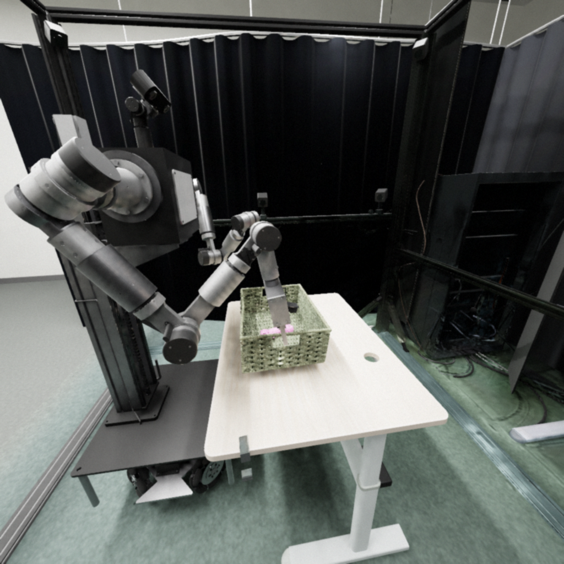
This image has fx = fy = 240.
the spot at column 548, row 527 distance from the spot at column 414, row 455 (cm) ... 43.3
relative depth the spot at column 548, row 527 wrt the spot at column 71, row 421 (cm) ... -44.5
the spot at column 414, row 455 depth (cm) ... 110.0
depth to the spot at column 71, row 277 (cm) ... 73.5
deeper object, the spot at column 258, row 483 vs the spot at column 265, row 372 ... spot at column 258, row 483
